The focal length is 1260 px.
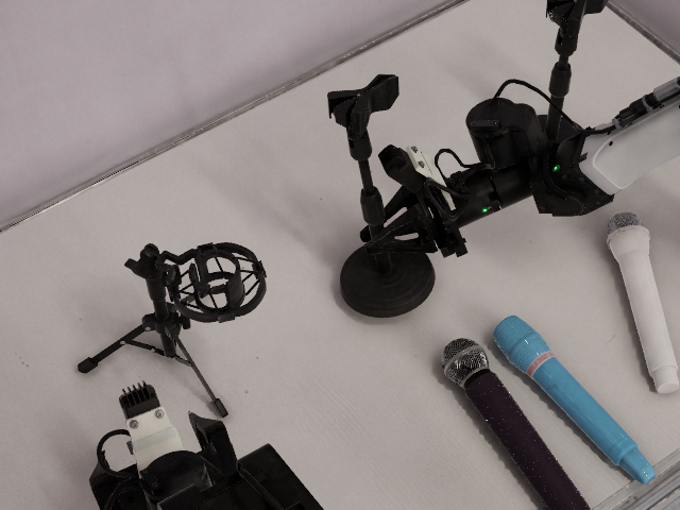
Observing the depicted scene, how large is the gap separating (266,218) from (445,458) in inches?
15.58

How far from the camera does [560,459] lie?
4.414 ft

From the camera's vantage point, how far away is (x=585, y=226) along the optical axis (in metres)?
1.544

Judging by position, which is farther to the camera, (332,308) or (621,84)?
(621,84)

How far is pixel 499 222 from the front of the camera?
61.03 inches

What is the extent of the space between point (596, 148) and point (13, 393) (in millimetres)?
694

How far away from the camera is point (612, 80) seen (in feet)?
5.581

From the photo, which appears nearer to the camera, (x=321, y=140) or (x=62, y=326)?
(x=62, y=326)

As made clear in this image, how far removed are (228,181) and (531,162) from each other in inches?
17.03

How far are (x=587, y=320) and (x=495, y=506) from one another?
10.48 inches

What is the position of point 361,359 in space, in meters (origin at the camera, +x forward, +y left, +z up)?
(1.429, -0.025, -0.119)

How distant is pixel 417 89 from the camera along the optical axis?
1.696m

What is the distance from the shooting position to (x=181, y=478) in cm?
108.8

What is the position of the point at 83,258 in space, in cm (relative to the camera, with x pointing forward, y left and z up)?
(152.7, 31.1, -0.5)

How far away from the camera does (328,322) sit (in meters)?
1.462

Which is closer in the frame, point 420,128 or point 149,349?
point 149,349

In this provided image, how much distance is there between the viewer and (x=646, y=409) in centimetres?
138.2

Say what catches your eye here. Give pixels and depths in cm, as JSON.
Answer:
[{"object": "blue microphone", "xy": [604, 430], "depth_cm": 132.9}, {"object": "white microphone", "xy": [641, 287], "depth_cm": 143.9}, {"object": "black tripod microphone stand", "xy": [167, 315], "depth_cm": 136.2}, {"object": "purple glitter microphone", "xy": [549, 483], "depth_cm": 128.8}]
